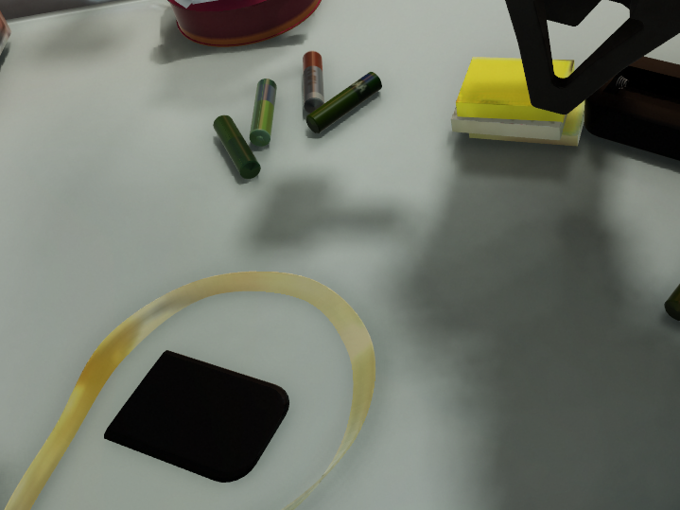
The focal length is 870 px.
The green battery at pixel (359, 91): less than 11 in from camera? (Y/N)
N.
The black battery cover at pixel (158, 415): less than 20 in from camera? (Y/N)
Y.
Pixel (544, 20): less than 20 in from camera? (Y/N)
Y.
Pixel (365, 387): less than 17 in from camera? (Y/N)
Y.
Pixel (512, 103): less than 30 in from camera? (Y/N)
Y.
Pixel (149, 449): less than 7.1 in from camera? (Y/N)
N.
